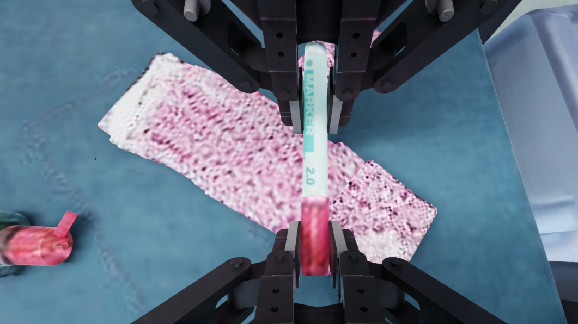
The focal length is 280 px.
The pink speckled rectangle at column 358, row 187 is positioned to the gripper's right.
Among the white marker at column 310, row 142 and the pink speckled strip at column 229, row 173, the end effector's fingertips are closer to the white marker.
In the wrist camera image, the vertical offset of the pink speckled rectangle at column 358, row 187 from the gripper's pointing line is 10 mm up.
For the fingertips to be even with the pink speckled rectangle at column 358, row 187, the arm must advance 70 mm.
